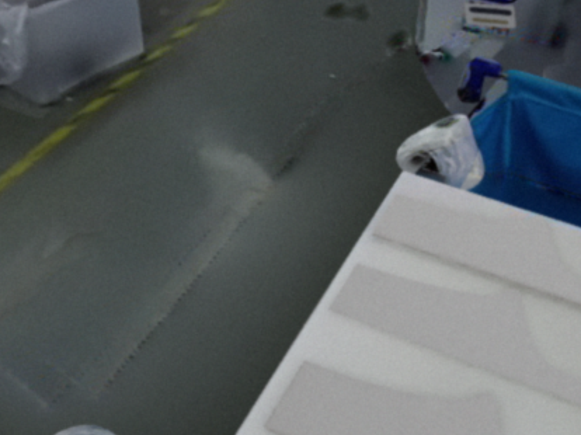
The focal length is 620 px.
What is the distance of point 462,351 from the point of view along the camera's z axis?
59.5cm

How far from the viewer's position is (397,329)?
0.620 m

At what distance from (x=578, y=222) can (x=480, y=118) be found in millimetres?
299

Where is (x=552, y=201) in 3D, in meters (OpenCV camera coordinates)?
(0.475, -0.030, 1.082)

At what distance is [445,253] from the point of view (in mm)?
682

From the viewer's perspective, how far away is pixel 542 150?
1052mm

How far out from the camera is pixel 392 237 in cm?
70.5

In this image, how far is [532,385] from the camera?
56.3cm

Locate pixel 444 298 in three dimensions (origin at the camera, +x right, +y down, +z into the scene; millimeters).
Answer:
(164, 86, 646)

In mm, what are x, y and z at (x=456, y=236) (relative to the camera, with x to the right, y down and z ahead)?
(192, 22, 701)

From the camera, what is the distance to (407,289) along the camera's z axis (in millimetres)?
657

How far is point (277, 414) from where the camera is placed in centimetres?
55.4

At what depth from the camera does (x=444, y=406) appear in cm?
54.9

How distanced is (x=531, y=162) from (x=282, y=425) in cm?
74.1

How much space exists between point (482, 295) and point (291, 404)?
0.779ft

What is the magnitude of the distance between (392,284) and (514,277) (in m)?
0.134
